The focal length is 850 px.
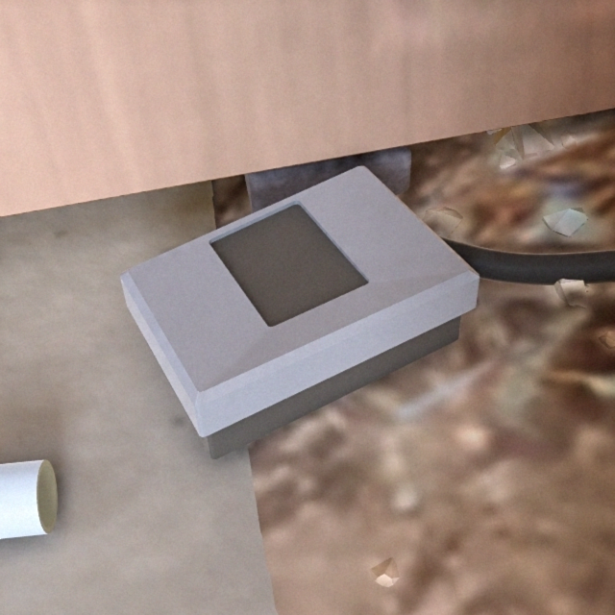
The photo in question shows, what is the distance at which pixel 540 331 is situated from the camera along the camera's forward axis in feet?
1.18

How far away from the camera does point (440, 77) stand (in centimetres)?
38.5

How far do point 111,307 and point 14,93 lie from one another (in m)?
0.10

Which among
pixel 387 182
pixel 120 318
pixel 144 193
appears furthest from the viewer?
pixel 144 193

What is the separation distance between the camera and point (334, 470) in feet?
1.07

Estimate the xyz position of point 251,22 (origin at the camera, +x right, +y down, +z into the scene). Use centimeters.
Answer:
(-2.4, -12.0, 35.8)

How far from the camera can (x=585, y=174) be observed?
40.0 centimetres

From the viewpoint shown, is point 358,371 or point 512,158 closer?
point 358,371

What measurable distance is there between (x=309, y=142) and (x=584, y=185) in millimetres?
130

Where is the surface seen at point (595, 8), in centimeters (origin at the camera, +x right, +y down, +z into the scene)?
(12.9, -13.4, 38.2)

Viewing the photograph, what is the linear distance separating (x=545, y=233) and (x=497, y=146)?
6.0 cm

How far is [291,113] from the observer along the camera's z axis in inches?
15.03

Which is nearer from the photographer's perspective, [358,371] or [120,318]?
[358,371]

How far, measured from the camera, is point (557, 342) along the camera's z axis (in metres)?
0.35

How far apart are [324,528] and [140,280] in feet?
0.40

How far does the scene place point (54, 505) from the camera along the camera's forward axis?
32.6 centimetres

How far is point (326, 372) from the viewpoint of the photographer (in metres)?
0.33
